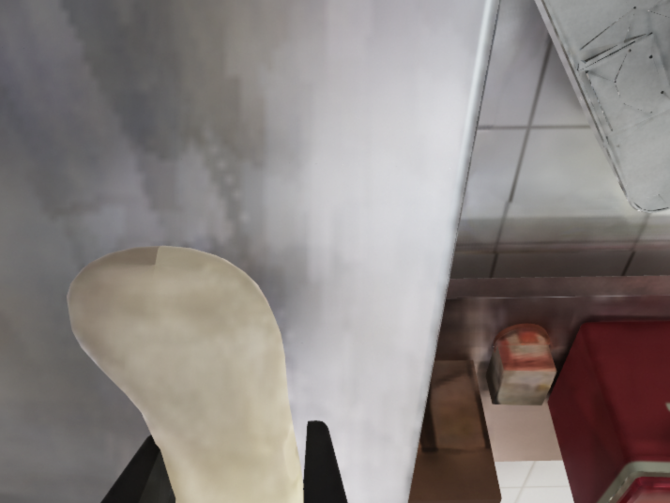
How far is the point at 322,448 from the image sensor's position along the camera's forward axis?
108mm

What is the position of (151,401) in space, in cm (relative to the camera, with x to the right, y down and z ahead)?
(-2.7, 2.2, 9.6)

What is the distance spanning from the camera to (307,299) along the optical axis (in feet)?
0.683

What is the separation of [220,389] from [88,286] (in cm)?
2.4

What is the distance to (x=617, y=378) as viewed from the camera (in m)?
1.250

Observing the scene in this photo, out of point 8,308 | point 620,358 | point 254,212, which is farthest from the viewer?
point 620,358

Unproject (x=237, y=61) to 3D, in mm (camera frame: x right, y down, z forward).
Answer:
(-22, -43, 148)

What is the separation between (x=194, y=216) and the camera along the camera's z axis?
18.1 cm

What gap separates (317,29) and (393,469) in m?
0.215

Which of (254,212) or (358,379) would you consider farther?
(358,379)

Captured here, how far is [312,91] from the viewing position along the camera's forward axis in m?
0.154

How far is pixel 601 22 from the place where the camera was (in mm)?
772

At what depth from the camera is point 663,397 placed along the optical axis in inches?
48.05

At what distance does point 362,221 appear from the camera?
7.25 inches

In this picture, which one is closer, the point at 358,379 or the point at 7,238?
the point at 7,238

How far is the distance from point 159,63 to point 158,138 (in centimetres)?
2.1

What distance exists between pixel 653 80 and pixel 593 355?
0.643 metres

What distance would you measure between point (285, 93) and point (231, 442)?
0.279 ft

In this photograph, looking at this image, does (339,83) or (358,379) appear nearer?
(339,83)

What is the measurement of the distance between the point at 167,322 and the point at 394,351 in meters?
0.152

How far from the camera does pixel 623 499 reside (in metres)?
1.162

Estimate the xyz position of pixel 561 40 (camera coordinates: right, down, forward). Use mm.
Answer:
(274, -255, 786)

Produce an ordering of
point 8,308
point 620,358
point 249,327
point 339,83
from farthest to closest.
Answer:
point 620,358 > point 8,308 > point 339,83 > point 249,327
